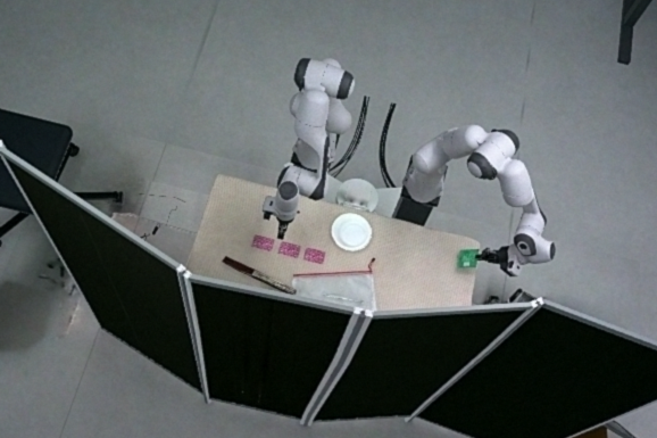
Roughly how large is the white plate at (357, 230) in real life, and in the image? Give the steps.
Physical size: about 17.0 cm
Edges: (331, 232), (371, 232)
Size in the image = 371 - 331 = 40 px
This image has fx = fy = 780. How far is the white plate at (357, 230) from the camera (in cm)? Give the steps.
Distance from the camera = focal length * physical size / size in the image = 780 * 17.0 / 40 = 331.5 cm
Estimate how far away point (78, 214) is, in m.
2.25
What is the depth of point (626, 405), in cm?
273.4
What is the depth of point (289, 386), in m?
3.09
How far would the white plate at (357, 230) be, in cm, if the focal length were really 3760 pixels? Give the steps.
Distance from the camera = focal length * physical size / size in the image = 3760 * 17.0 / 40 = 1598.0 cm
